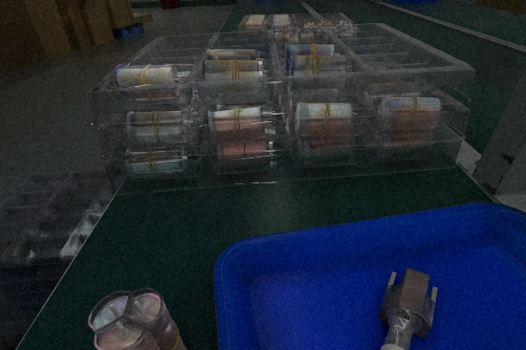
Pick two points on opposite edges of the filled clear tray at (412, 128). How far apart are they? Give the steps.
Actual size ~ 39.0 cm
Opposite edges: (101, 143), (467, 121)
Size in the image = sqrt((467 - 101)**2 + (143 - 121)**2) = 367 px
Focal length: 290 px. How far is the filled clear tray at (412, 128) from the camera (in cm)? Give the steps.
Distance = focal length * actual size / size in the image = 290 * 39.0 / 367 = 30.8 cm
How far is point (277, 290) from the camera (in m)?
0.218
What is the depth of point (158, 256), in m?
0.255
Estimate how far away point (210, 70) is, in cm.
31.3
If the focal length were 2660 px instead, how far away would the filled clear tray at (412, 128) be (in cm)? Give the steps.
Distance = focal length * actual size / size in the image = 2660 * 39.0 / 367 = 282.7 cm
